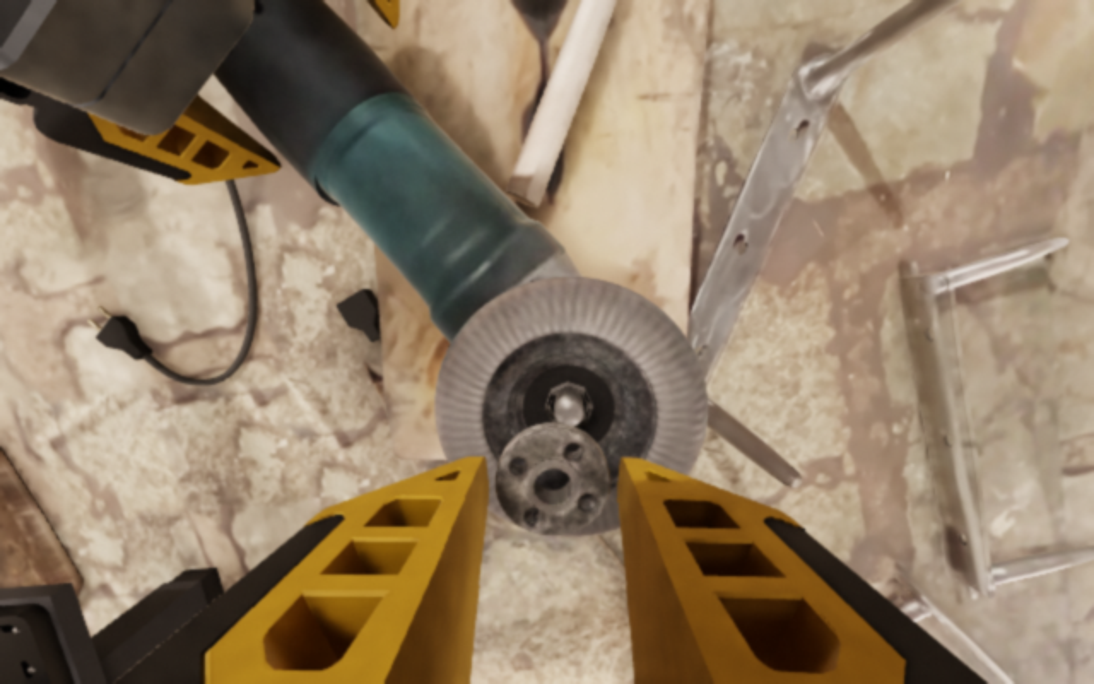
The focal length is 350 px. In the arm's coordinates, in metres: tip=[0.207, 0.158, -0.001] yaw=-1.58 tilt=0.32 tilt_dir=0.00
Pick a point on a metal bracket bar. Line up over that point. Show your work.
Metal bracket bar: pixel (764, 178)
Going straight down, the gripper lands at: (554, 416)
Error right in the picture ~ 0.188 m
Error up in the picture ~ 0.146 m
Picture right, in the arm's axes = (cos(yaw), sin(yaw)) = (cos(-1.58), sin(-1.58)) = (-0.009, -1.000)
Picture up, in the arm's axes = (-sin(yaw), cos(yaw)) = (1.000, -0.009)
Move = error right * picture right + error up * picture up = 0.188 * (-0.009, -1.000) + 0.146 * (1.000, -0.009) = (0.144, -0.189) m
Goal = tip + move = (0.207, 0.158) + (0.144, -0.189) = (0.351, -0.031) m
Length of the move = sqrt(0.144**2 + (-0.189)**2) = 0.238 m
Already lined up (within 0.02 m)? 0.238 >= 0.02, so no
